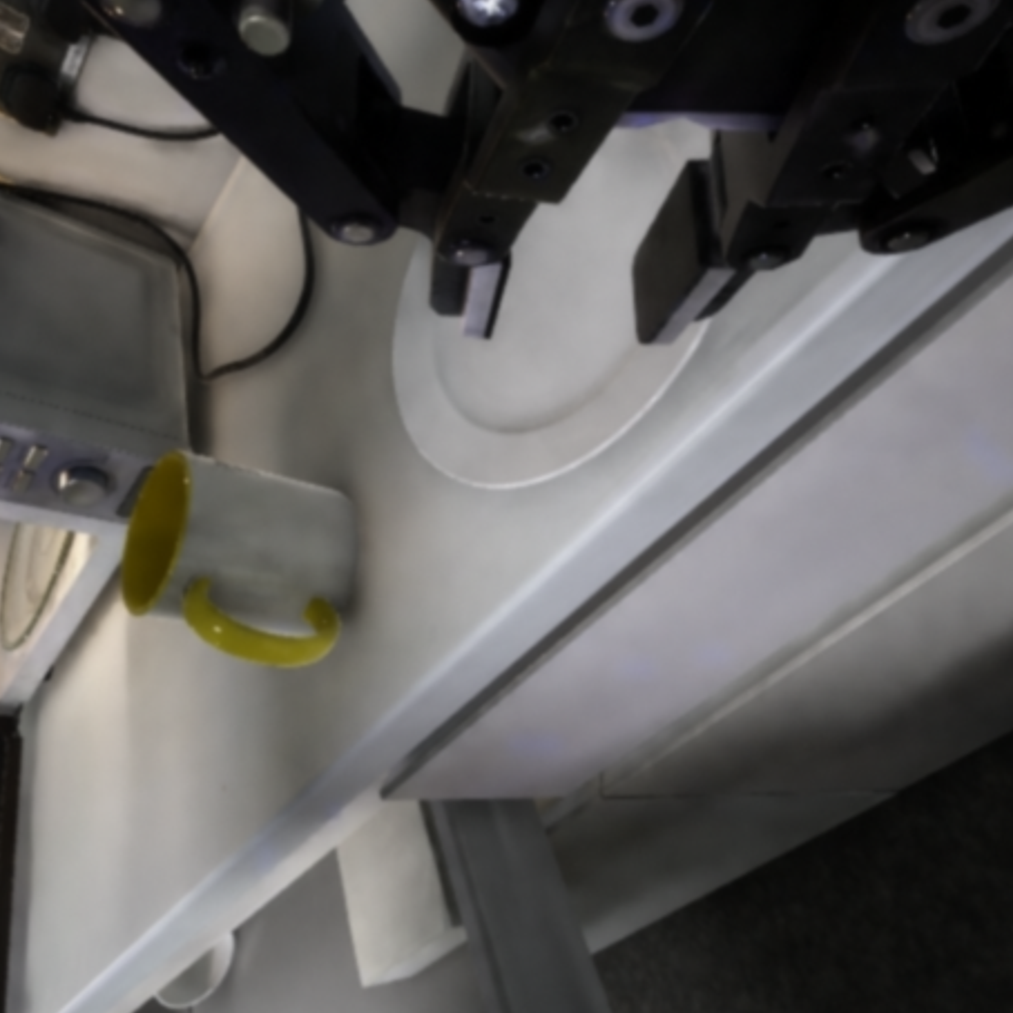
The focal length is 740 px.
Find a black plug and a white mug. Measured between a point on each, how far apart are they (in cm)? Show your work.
Black plug: pixel (25, 81), depth ≈ 62.3 cm
White mug: pixel (226, 521), depth ≈ 34.4 cm
Difference in the image plane ≈ 40.3 cm
Depth difference = 62.3 − 34.4 = 27.9 cm
Distance = √(difference in the image plane² + depth difference²) = √(40.3² + 27.9²) = 49.0 cm
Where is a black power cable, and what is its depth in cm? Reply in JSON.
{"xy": [155, 228], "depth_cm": 72.9}
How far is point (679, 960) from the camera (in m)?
1.057
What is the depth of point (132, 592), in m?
0.373
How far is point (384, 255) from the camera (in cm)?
45.4
